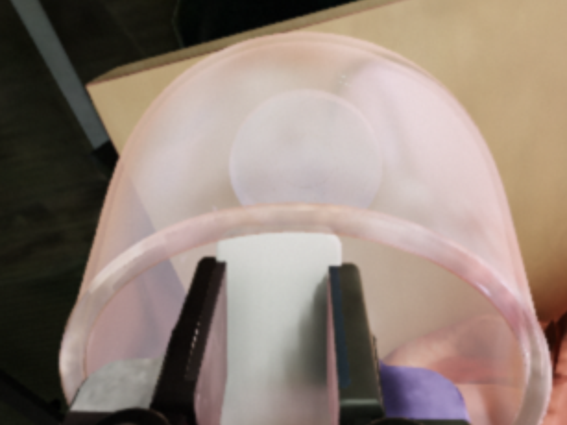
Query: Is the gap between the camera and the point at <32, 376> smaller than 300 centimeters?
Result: Yep.
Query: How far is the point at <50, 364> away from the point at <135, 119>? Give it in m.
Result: 1.467
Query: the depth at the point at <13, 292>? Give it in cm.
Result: 122.3
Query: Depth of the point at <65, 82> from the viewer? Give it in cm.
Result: 92.2
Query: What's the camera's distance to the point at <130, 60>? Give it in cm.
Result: 89.3
